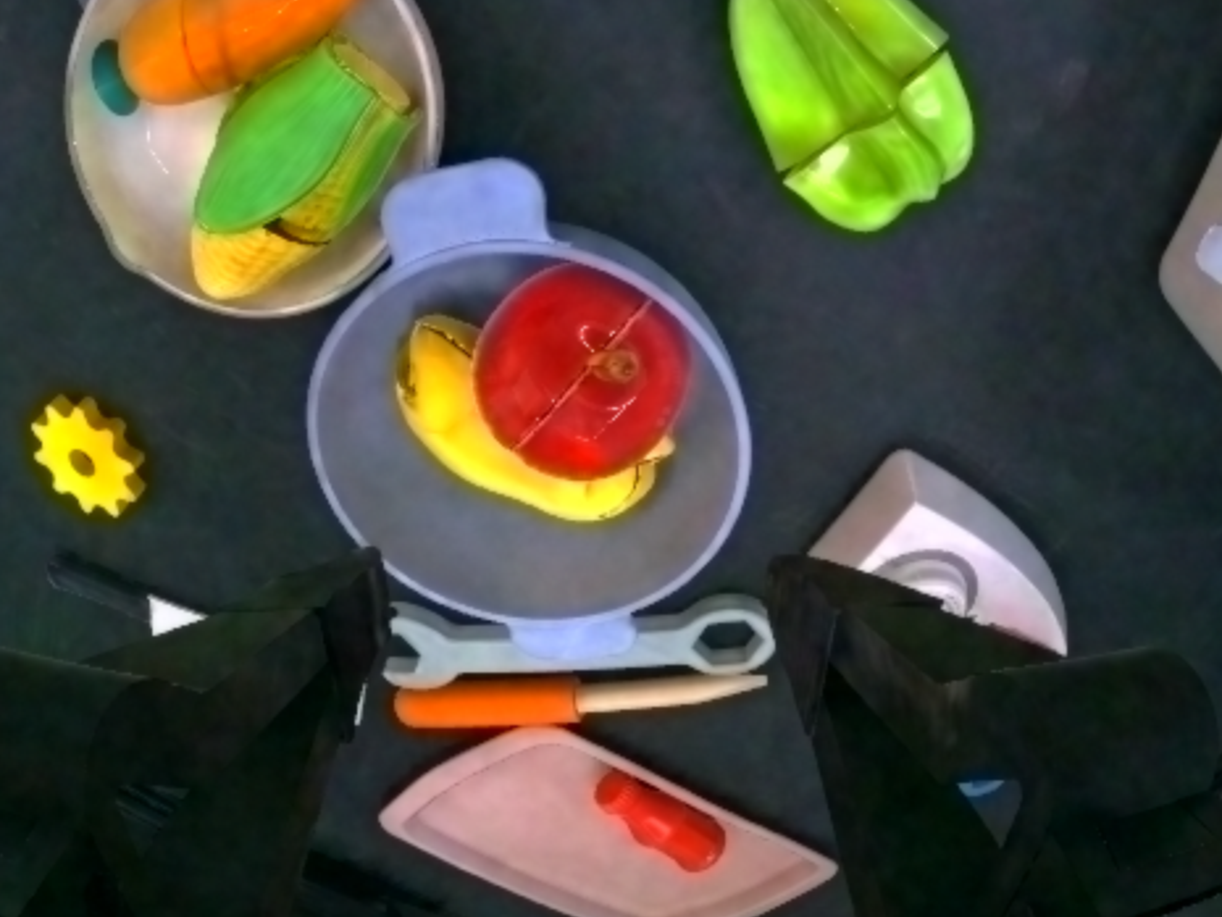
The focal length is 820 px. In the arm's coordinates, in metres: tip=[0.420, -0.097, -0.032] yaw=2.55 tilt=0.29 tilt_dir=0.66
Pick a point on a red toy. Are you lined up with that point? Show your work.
Red toy: at (576, 311)
Going straight down, the gripper lands at: (599, 407)
Error right in the image ~ -0.006 m
Error up in the image ~ 0.019 m
Image right, in the arm's axes = (cos(yaw), sin(yaw)) = (cos(2.55), sin(2.55)) = (-0.830, 0.558)
Image up, in the arm's axes = (-sin(yaw), cos(yaw)) = (-0.558, -0.830)
Move = error right * image right + error up * image up = -0.006 * (-0.830, 0.558) + 0.019 * (-0.558, -0.830) = (-0.006, -0.019) m
New position = tip + move = (0.420, -0.097) + (-0.006, -0.019) = (0.414, -0.116) m
Distance to move = sqrt((-0.006)**2 + (-0.019)**2) = 0.01992 m
Lined up (within 0.02 m)? 0.01992 < 0.02, so yes
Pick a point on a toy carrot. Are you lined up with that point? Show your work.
Toy carrot: at (161, 38)
Going straight down, the gripper lands at: (599, 407)
Error right in the image ~ -0.117 m
Error up in the image ~ 0.084 m
Image right, in the arm's axes = (cos(yaw), sin(yaw)) = (cos(2.55), sin(2.55)) = (-0.830, 0.558)
Image up, in the arm's axes = (-sin(yaw), cos(yaw)) = (-0.558, -0.830)
Move = error right * image right + error up * image up = -0.117 * (-0.830, 0.558) + 0.084 * (-0.558, -0.830) = (0.050, -0.135) m
New position = tip + move = (0.420, -0.097) + (0.050, -0.135) = (0.470, -0.232) m
Distance to move = sqrt(0.050**2 + (-0.135)**2) = 0.144 m
Lined up (within 0.02 m)? 0.144 >= 0.02, so no
